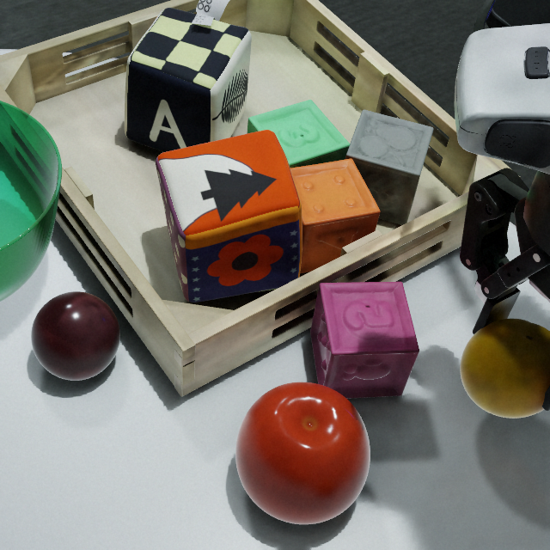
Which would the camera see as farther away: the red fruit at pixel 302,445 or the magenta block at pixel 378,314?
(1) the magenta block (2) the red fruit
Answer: (1)
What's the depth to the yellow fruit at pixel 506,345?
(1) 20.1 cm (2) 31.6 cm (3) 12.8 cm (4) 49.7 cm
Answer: (4)
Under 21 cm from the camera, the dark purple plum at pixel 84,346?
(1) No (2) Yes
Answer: (1)
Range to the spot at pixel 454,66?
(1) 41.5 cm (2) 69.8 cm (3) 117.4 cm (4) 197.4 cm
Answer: (4)
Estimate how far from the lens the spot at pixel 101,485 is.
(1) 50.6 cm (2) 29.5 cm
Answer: (1)
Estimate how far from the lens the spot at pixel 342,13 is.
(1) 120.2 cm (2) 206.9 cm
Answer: (2)
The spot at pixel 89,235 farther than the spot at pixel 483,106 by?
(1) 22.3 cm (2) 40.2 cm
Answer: (1)
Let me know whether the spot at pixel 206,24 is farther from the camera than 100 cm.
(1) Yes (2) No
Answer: (2)
